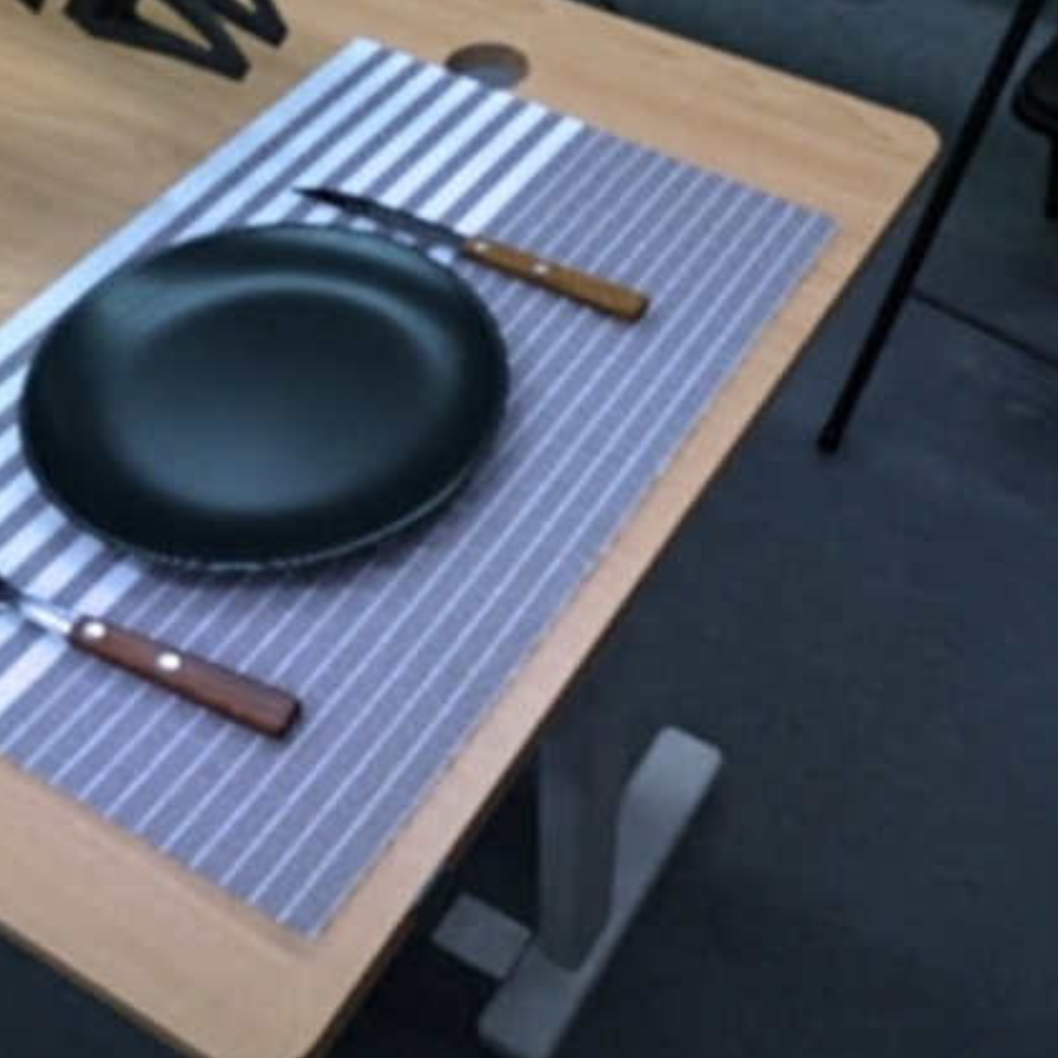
[request] will need to grip the dark round dish located at [279, 459], how wide is it
A. 6.6 cm
B. 37.9 cm
C. 11.8 cm
D. 21.1 cm
[reply] D. 21.1 cm
